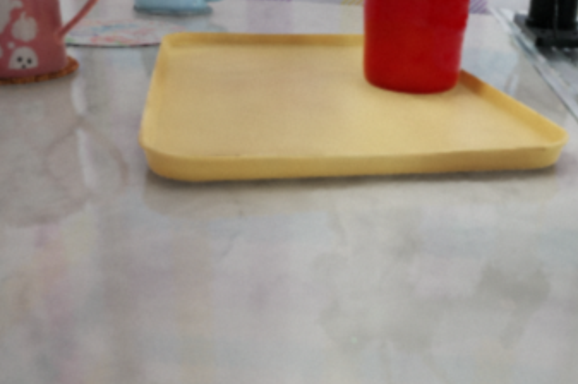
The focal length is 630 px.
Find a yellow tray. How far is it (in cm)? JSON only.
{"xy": [282, 86], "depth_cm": 52.2}
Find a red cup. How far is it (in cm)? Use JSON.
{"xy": [414, 47], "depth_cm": 50.2}
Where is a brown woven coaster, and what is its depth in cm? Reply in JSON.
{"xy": [72, 64], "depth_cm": 55.3}
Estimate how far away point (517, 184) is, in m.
0.37
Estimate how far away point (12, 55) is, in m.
0.49
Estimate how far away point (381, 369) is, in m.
0.21
